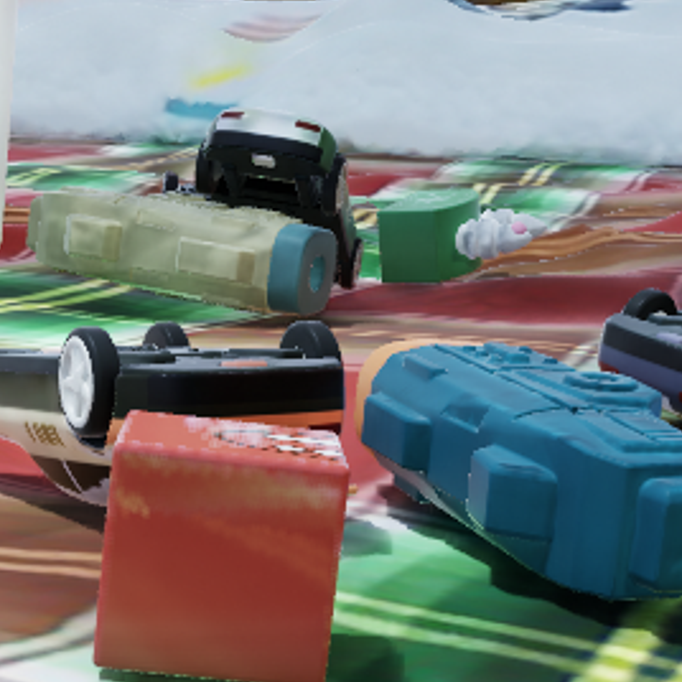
Input: What is the depth value of the teal toy near x=497, y=451?
1: 5 cm
2: 11 cm
3: 7 cm
4: 17 cm
Output: 4
Input: The small red block near x=189, y=584 or the khaki toy near x=273, y=271, farther from camera?
1: the small red block
2: the khaki toy
Output: 2
Input: Give me the longest visible dimension of the khaki toy near x=273, y=271.
1: 9 cm
2: 6 cm
3: 4 cm
Output: 2
Input: Can you estimate how far the khaki toy near x=273, y=271 is from the small red block near x=189, y=584?
1: 9 cm
2: 19 cm
Output: 2
